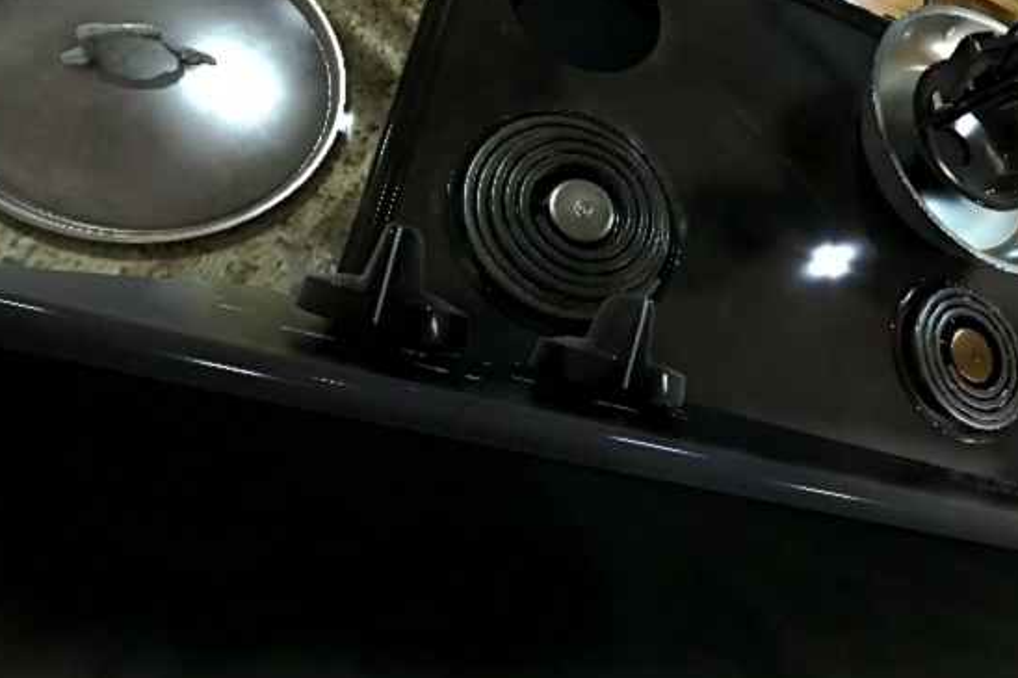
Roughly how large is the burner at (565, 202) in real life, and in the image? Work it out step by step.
Physical span ≈ 15.2 cm
Endpoints: (512, 149), (642, 279)
Span in the image = √((642 - 512)² + (279 - 149)²) = 184 px
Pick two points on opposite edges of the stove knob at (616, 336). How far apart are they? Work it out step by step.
Physical span ≈ 3.0 cm
Endpoints: (603, 389), (627, 293)
Span in the image = √((627 - 603)² + (389 - 293)²) = 99 px
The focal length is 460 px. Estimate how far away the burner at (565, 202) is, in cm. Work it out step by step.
Distance = focal length × physical span / span in the image = 460 × 15.2 / 184 = 38.0 cm
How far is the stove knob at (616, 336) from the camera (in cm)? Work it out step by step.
Distance = focal length × physical span / span in the image = 460 × 3.0 / 99 = 13.9 cm
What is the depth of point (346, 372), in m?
0.074
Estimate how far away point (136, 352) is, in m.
0.065
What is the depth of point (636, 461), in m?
0.081
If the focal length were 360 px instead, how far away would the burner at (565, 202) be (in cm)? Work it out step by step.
Distance = focal length × physical span / span in the image = 360 × 15.2 / 184 = 29.7 cm
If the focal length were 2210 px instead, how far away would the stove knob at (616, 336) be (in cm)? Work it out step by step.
Distance = focal length × physical span / span in the image = 2210 × 3.0 / 99 = 67.0 cm
